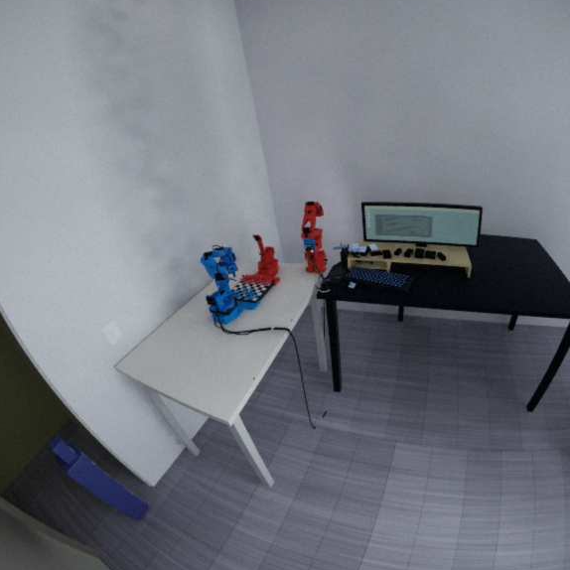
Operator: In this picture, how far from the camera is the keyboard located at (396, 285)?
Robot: That's 1.21 metres.
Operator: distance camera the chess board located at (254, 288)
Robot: Around 1.38 metres.
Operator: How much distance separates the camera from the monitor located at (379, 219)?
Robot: The depth is 1.39 metres.
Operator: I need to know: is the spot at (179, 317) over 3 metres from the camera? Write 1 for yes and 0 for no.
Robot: 0
